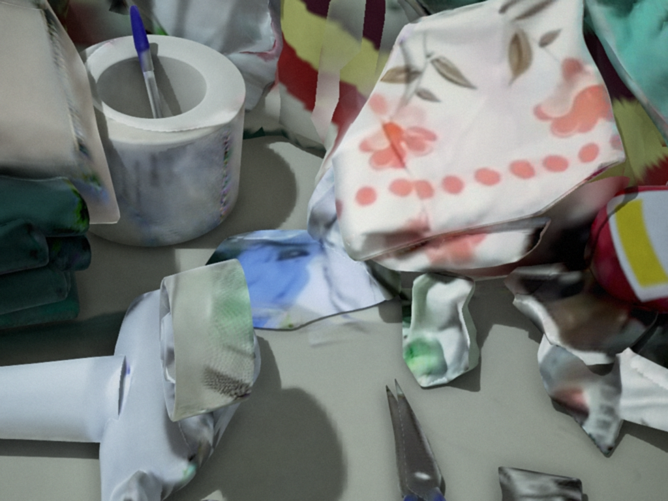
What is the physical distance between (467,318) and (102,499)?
25.9 cm

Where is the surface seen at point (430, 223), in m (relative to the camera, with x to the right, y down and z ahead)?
(0.062, -0.017, 0.615)

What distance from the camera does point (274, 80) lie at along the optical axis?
29.73 inches

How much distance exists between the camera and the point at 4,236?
0.519 metres

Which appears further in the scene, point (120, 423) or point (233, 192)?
point (233, 192)

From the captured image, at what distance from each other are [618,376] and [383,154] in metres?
0.209

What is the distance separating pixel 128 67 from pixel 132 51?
0.041 feet

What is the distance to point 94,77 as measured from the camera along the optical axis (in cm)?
65.8

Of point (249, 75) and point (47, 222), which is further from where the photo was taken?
point (249, 75)

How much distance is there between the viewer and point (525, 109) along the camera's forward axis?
0.657 metres

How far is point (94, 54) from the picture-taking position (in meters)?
0.678

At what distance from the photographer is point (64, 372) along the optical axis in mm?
551

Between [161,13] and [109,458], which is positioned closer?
[109,458]

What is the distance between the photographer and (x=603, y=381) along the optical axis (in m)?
0.607

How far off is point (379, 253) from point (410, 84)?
0.439 ft

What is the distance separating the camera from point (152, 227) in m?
0.663

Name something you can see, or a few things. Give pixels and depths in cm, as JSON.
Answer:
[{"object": "crumpled wrapper", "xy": [453, 332], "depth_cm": 62.9}, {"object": "white cloth", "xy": [425, 201], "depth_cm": 62.1}, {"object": "dark green folded fabric", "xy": [61, 222], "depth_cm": 53.3}, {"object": "white tape dispenser", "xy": [179, 382], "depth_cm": 46.7}]

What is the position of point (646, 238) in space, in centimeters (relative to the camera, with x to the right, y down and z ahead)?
(20.3, -0.8, 62.6)
